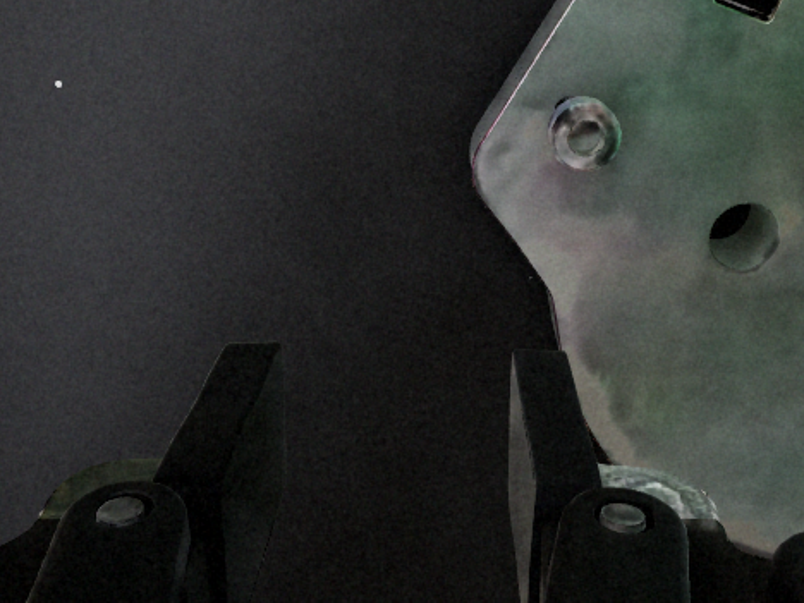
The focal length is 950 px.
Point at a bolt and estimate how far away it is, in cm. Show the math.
Pixel: (588, 131)
Endpoints: (584, 96), (584, 171)
Size in the image = 171 - 96 = 75 px
Physical size ~ 1.3 cm
Distance from the camera = focal length * physical size / size in the image = 950 * 1.3 / 75 = 16.5 cm
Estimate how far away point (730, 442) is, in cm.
22.0
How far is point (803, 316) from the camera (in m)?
0.21
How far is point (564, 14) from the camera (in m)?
0.19
